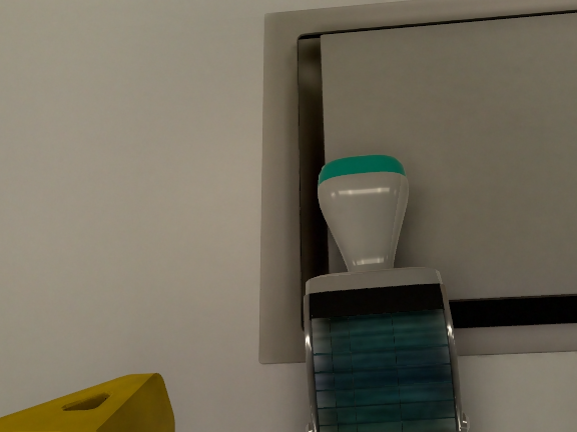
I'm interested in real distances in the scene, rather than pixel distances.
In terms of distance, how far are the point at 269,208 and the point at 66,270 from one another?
70 mm

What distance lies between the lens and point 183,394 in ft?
0.539

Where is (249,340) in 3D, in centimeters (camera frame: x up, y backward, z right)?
(-3.8, -16.8, -1.2)

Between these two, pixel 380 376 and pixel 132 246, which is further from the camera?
pixel 132 246

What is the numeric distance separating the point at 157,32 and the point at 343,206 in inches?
4.72

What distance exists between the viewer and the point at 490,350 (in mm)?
155

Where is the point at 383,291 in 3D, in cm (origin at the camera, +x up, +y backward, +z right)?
(-2.0, -14.1, 2.4)

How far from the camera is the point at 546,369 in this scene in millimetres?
152

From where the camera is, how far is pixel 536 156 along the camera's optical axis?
0.177m

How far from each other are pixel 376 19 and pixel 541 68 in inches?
2.50

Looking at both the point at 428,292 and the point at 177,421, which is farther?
the point at 177,421

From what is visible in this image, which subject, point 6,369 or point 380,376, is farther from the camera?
point 6,369

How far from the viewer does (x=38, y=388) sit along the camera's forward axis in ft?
0.562

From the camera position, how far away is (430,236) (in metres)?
0.172

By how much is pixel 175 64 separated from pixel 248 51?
0.029 metres

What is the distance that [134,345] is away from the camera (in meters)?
0.173

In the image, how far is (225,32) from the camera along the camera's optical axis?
0.719 ft
